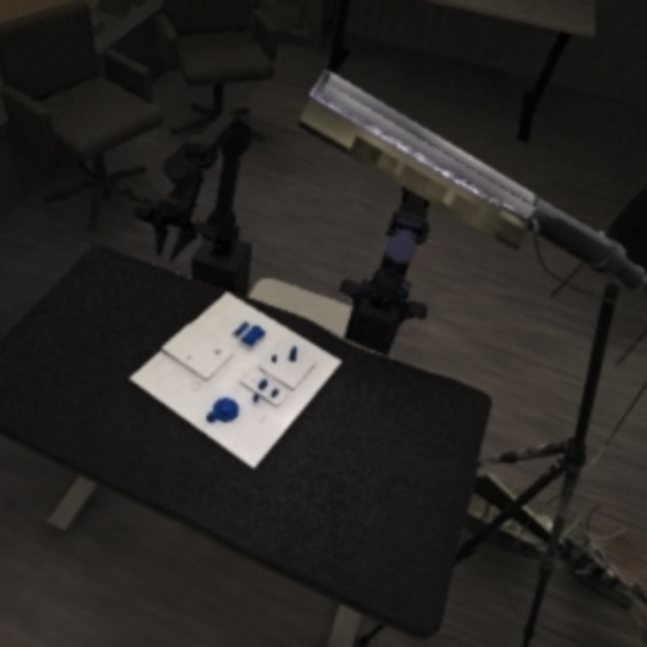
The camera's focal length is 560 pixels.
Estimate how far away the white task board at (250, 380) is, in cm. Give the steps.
Actual span ≈ 38.0 cm
Endpoints: (180, 330), (297, 415)
Span in the image = sqrt((297 - 180)^2 + (415 - 330)^2) = 145 px
Depth = focal length * actual span / span in the image = 560 * 38.0 / 145 = 146.8 cm
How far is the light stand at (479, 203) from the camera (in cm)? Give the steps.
Actual span ≈ 8.4 cm
Endpoints: (467, 224), (497, 173)
Span in the image = sqrt((497 - 467)^2 + (224 - 173)^2) = 59 px
Depth = focal length * actual span / span in the image = 560 * 8.4 / 59 = 79.7 cm
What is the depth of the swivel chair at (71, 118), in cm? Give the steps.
Actual span ≈ 64.4 cm
Endpoints: (22, 133), (152, 95)
Span in the image = sqrt((152 - 22)^2 + (133 - 95)^2) = 135 px
Depth = focal length * actual span / span in the image = 560 * 64.4 / 135 = 267.1 cm
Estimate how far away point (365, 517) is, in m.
1.214
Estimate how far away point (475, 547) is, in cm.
139.8
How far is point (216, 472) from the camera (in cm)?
125.3
